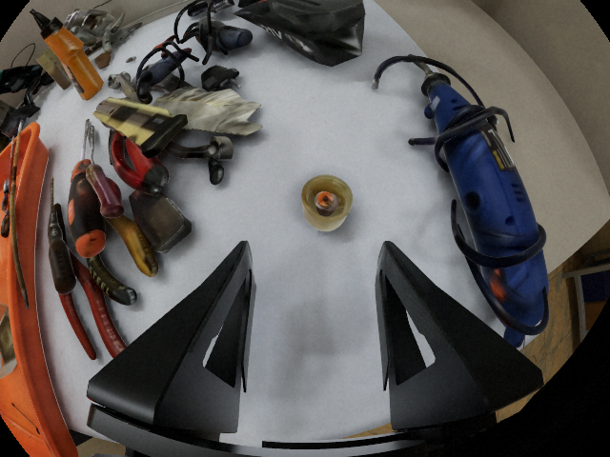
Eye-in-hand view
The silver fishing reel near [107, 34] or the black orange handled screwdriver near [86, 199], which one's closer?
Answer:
the black orange handled screwdriver
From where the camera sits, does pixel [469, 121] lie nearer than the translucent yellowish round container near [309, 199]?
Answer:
yes
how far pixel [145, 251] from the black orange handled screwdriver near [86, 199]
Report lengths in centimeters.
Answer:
6.3 centimeters
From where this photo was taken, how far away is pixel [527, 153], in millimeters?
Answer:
185 millimeters
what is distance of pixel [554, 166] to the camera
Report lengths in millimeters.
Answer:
183 millimeters
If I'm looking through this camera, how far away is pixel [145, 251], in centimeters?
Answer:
13.8 centimeters
